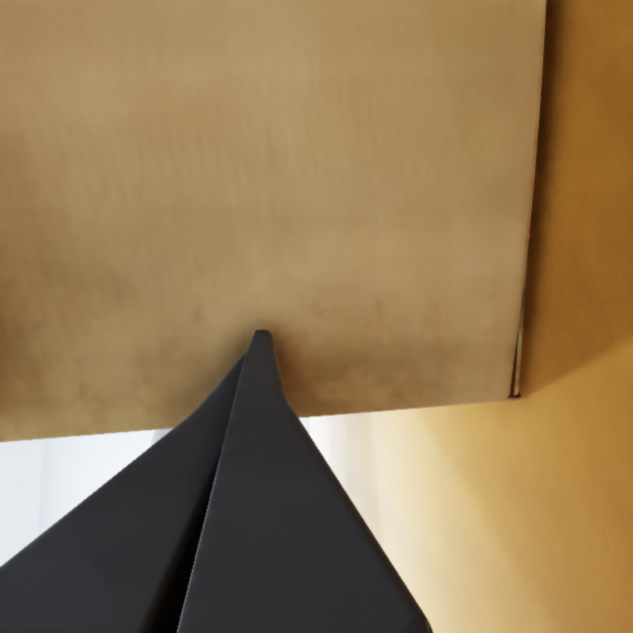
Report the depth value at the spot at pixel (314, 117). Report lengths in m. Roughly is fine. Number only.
0.09
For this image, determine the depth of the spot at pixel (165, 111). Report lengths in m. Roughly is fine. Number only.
0.09
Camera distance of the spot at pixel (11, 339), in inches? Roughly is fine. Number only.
4
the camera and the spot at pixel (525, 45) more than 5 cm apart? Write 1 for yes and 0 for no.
1
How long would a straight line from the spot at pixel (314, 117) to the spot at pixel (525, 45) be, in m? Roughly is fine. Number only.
0.05
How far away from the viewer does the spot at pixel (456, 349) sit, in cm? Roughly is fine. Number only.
11
